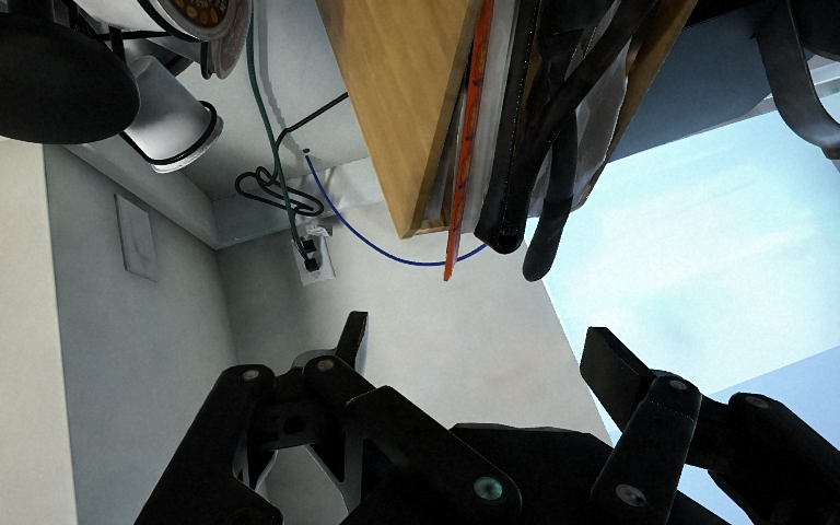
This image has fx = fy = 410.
Prompt: What is the fingertip distance to the coffee pod carousel @ (77,107) (cm)? A rough figure will do.
Response: 19cm

Prompt: My fingers vs the black utensils @ (505,226): how far apart, left to right (cm)? A rough figure will do.
Response: Right by 3cm

Prompt: Along the approach direction, how far must the gripper still advance to reach the black utensils @ (505,226) (cm)? A rough figure will do.
Response: 10cm

Prompt: How far left or right of the fingertips is the point at (553,201) (cm)? A rough figure will do.
Response: Right by 8cm

